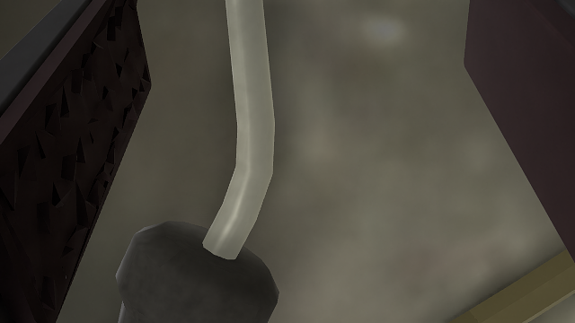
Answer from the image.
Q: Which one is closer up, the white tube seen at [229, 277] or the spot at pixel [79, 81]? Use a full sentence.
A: In the depth comparison of the white tube seen at [229, 277] and the spot at pixel [79, 81], the closer one is the spot at pixel [79, 81].
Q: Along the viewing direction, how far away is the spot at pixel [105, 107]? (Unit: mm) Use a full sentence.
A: From where the picture was taken, the spot at pixel [105, 107] is about 76 mm away.
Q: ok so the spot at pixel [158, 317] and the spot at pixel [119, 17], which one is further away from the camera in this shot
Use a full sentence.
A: Of the two, the spot at pixel [158, 317] and the spot at pixel [119, 17], the farther is the spot at pixel [158, 317].
